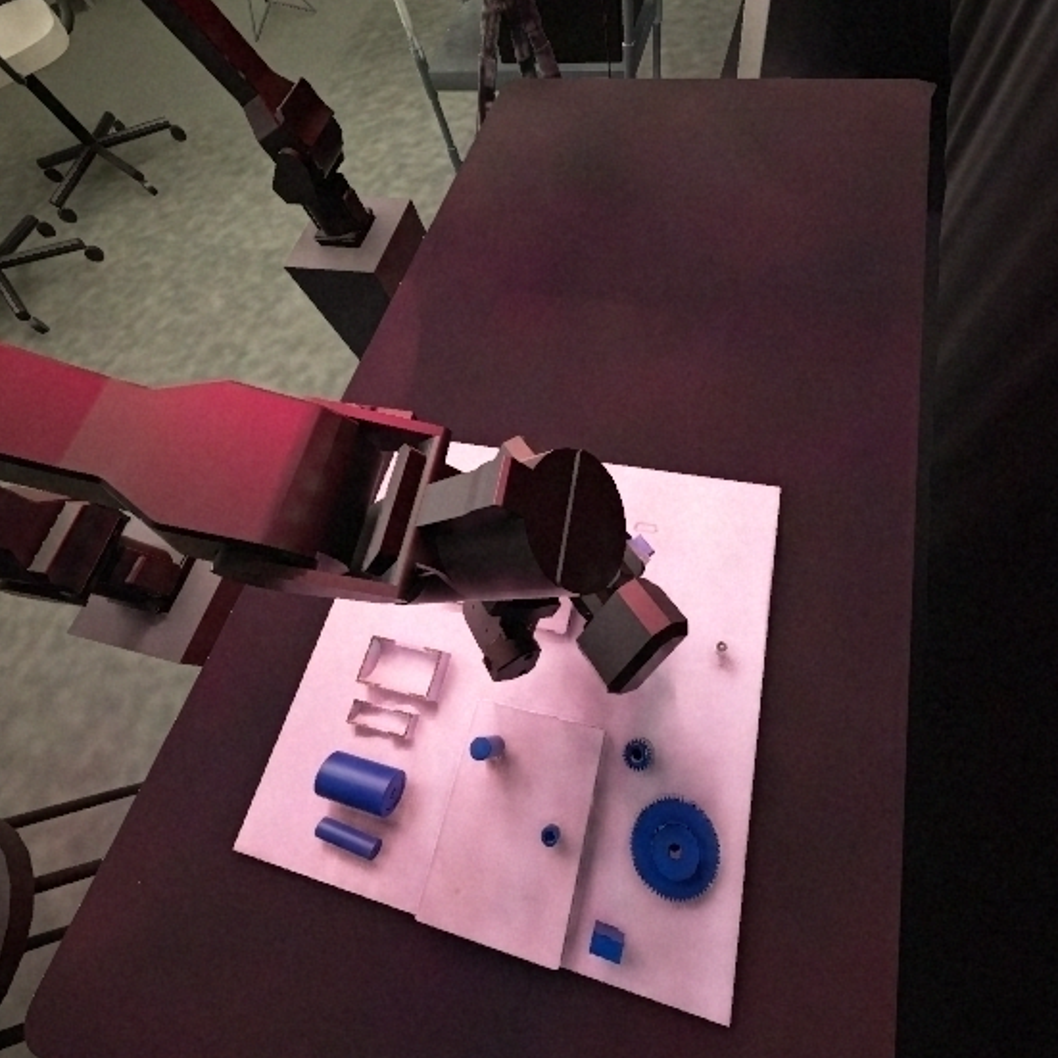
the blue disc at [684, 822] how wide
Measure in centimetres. 6.2 cm
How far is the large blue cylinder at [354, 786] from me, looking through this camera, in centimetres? 36.9 cm
